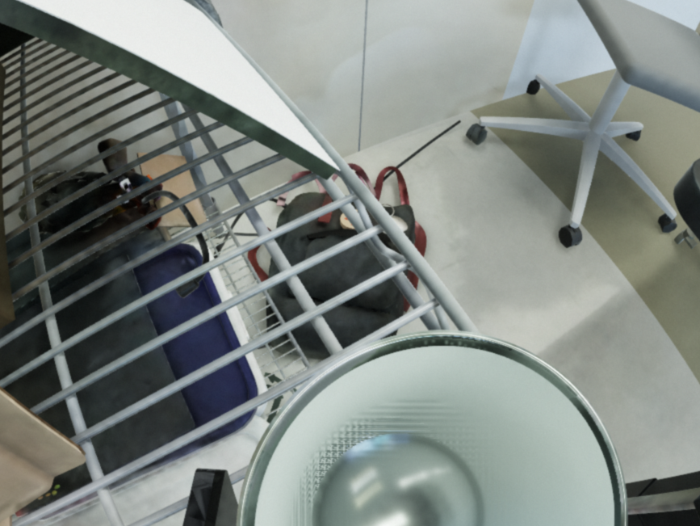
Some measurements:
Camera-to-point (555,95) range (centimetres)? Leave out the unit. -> 124.5
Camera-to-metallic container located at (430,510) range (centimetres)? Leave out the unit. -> 12.2
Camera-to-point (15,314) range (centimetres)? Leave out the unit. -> 56.0
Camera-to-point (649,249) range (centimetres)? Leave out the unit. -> 107.1
